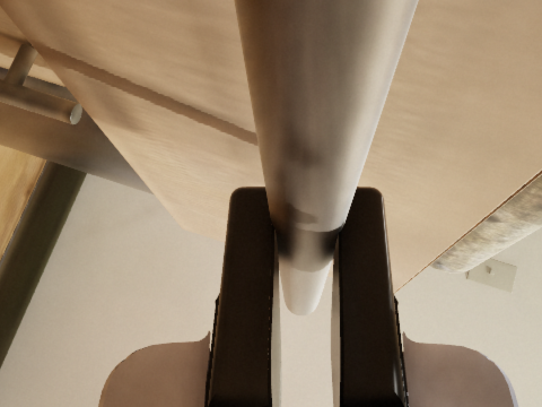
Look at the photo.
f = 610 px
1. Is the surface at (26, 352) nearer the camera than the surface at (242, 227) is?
No.
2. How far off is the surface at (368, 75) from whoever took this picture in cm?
3.5
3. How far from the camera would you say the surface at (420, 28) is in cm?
8.5
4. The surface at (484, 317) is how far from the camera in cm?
145.8
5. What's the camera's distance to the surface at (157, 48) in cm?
12.2
